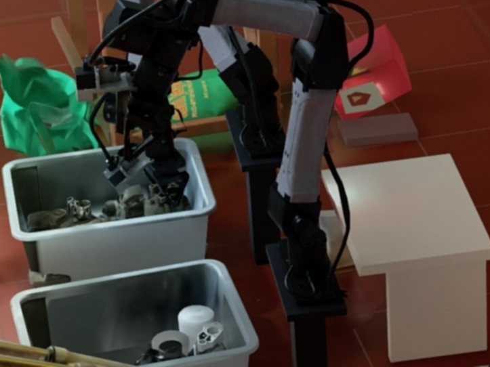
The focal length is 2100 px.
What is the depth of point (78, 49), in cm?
478.4
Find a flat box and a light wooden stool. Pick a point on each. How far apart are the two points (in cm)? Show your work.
Flat box: at (359, 134), depth ≈ 431.4 cm
Light wooden stool: at (391, 214), depth ≈ 361.2 cm
Gap in the image plane ≈ 10.8 cm
Depth gap = 431.4 − 361.2 = 70.2 cm
Distance = √(gap in the image plane² + depth gap²) = √(10.8² + 70.2²) = 71.0 cm
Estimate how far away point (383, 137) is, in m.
4.305
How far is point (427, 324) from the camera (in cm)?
356.2
